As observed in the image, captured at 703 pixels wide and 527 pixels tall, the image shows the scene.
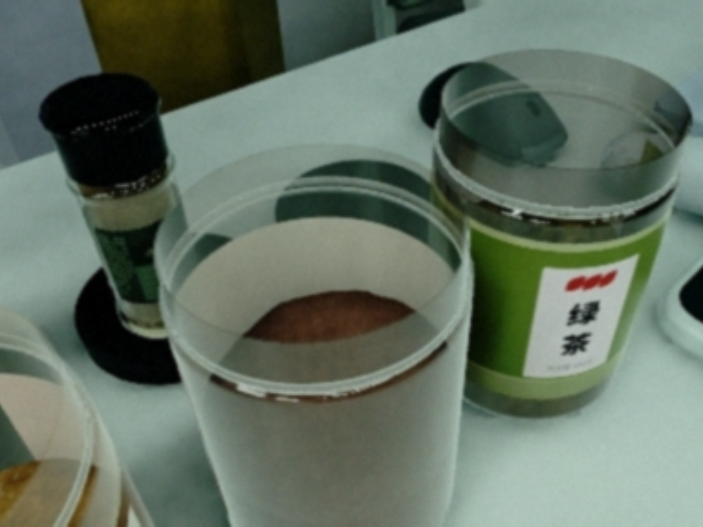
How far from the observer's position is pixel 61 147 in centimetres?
24.1

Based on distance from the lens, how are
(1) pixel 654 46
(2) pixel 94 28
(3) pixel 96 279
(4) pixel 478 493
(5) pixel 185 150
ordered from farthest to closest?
(2) pixel 94 28 → (1) pixel 654 46 → (5) pixel 185 150 → (3) pixel 96 279 → (4) pixel 478 493

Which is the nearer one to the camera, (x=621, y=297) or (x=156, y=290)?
(x=621, y=297)

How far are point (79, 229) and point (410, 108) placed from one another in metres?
0.221

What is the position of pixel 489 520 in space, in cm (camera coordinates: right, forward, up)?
(4.9, 23.5, -9.0)

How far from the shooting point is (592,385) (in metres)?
0.253

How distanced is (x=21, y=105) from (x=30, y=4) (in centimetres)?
23.2

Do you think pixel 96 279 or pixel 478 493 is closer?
pixel 478 493

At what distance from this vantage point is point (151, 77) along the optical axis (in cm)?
70.8

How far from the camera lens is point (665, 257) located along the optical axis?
333mm

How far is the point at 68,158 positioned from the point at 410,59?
328mm

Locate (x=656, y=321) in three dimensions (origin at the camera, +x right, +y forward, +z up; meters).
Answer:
(0.139, 0.301, -0.026)

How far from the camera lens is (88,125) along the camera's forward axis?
231mm

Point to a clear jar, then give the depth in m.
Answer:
(542, 204), 0.196 m

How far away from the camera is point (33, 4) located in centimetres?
153.1

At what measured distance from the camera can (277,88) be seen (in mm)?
484

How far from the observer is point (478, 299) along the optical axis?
230 millimetres

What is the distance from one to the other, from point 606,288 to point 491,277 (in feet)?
0.122
